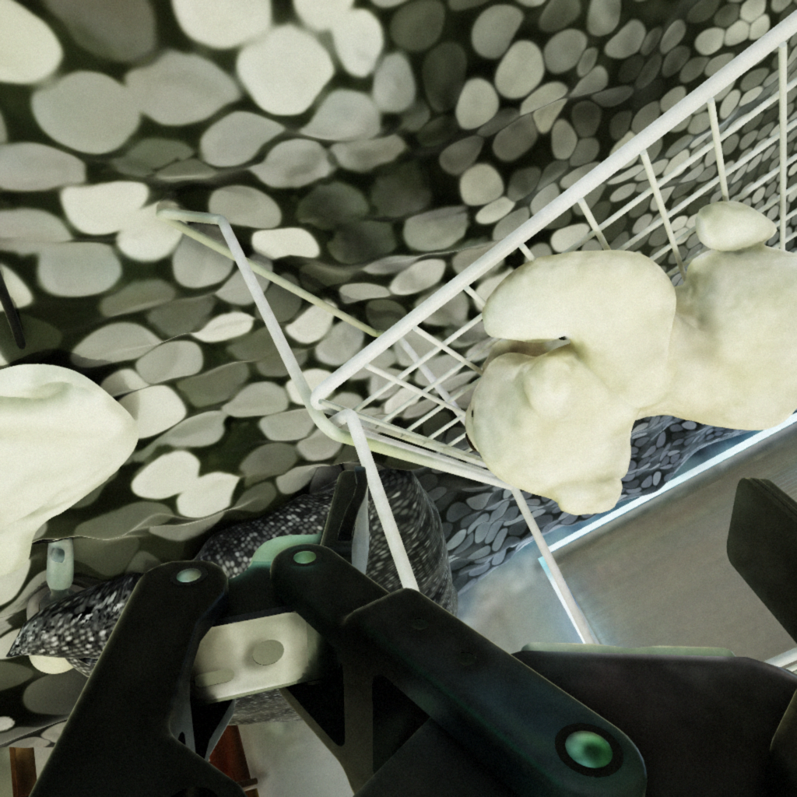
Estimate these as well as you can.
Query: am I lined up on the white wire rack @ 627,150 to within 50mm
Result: nope
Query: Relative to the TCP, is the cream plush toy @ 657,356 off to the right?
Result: yep
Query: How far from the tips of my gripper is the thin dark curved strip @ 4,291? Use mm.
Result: approx. 333mm
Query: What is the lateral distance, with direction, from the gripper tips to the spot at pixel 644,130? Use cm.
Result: 5.0cm right
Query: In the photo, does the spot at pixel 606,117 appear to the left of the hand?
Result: nope
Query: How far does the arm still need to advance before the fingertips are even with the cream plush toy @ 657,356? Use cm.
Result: approx. 10.9cm
